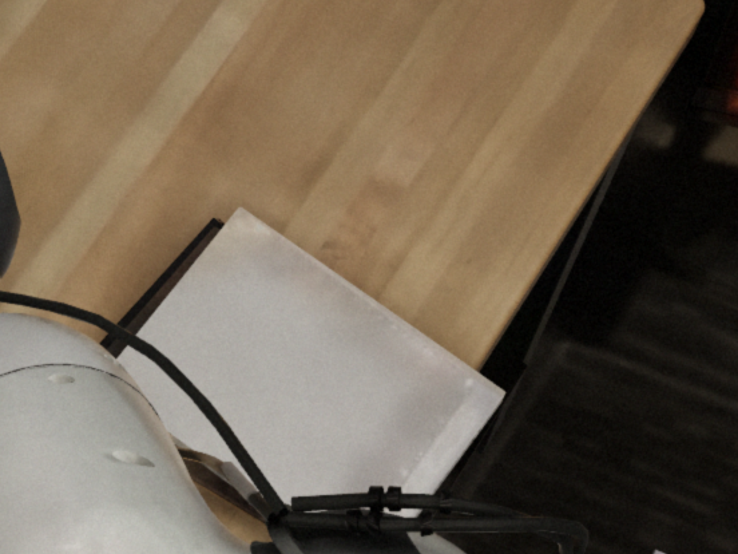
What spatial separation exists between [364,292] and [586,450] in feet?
3.587

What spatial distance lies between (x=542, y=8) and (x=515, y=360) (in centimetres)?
67.0

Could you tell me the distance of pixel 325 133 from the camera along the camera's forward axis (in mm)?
1300

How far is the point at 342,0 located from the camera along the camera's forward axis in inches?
52.71

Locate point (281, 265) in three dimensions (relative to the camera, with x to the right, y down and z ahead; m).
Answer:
(-0.057, -0.007, 1.208)

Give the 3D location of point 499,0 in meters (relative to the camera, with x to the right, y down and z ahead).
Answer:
(0.092, -0.196, 1.347)

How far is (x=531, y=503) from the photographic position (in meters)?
2.268

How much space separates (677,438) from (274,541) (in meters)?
1.705

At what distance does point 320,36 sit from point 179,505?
2.292 feet

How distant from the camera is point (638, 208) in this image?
233.0 cm

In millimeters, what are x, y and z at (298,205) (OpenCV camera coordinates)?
(-48, -49, 1279)

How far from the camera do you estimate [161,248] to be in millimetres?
1261

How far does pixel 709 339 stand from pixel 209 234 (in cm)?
125.6

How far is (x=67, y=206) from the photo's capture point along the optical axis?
1267 millimetres

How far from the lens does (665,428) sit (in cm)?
231.6

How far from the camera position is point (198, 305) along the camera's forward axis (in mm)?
1194

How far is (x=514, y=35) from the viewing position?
1.337m

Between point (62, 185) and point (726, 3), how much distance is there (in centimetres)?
86.0
